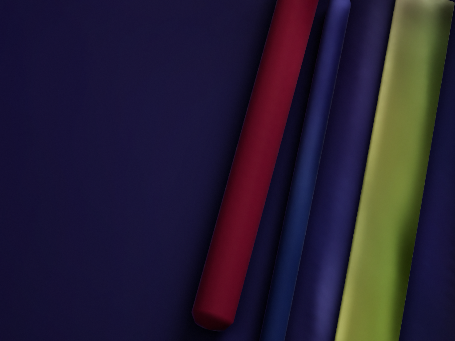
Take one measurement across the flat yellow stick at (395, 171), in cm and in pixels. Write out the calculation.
Physical span ≈ 2.0 cm
Endpoints: (365, 166), (426, 176)
Span in pixels = √((426 - 365)² + (176 - 166)²) = 62 px
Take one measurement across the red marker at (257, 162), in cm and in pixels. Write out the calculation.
Physical span ≈ 1.4 cm
Endpoints: (234, 157), (274, 167)
Span in pixels = √((274 - 234)² + (167 - 157)²) = 41 px
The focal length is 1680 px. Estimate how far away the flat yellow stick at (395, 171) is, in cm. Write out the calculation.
Distance from the camera = focal length · physical span / span in pixels = 1680 · 2.0 / 62 = 54.2 cm
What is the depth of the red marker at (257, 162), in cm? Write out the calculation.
Distance from the camera = focal length · physical span / span in pixels = 1680 · 1.4 / 41 = 57.4 cm
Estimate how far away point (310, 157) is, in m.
0.558
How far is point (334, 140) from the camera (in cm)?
56.8
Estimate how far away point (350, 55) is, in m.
0.580
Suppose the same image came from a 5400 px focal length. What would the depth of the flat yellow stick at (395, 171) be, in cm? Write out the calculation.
Distance from the camera = focal length · physical span / span in pixels = 5400 · 2.0 / 62 = 174.2 cm
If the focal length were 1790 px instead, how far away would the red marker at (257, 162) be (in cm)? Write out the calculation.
Distance from the camera = focal length · physical span / span in pixels = 1790 · 1.4 / 41 = 61.1 cm
